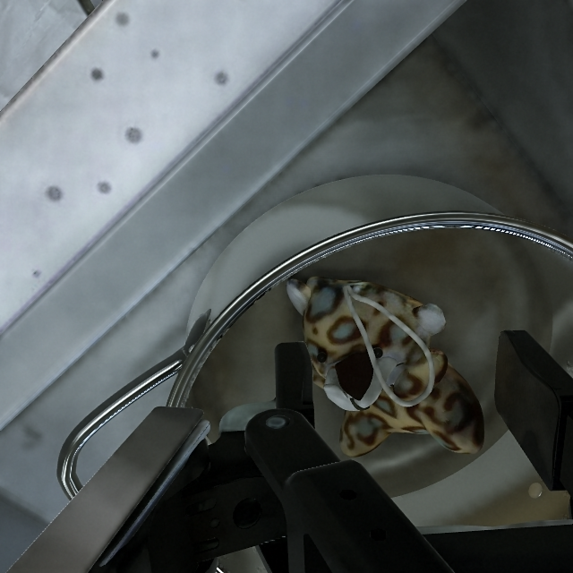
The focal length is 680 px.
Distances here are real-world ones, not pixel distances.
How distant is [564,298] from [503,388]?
0.164 ft

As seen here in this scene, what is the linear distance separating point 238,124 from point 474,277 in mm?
124

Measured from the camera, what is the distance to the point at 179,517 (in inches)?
4.46

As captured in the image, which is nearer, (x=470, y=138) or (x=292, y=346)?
(x=292, y=346)

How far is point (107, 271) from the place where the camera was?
0.13m

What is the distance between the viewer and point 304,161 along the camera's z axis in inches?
7.76

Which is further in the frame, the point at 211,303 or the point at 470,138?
the point at 470,138

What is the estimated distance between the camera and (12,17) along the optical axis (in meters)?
0.23

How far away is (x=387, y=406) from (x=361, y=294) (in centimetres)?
3.8

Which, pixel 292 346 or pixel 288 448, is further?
pixel 292 346

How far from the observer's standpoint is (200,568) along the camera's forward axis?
4.72 inches

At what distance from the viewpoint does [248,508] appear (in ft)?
0.39

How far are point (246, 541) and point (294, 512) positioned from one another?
0.03 meters

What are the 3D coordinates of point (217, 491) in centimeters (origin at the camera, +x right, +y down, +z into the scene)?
(-1.2, 3.5, 11.6)

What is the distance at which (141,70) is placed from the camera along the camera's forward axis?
11.8 cm

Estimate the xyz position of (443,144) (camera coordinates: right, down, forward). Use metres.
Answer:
(0.047, -0.042, 0.200)

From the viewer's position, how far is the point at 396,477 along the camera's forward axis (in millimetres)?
246

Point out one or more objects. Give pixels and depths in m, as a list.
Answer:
- small plush leopard (356, 329): 0.190 m
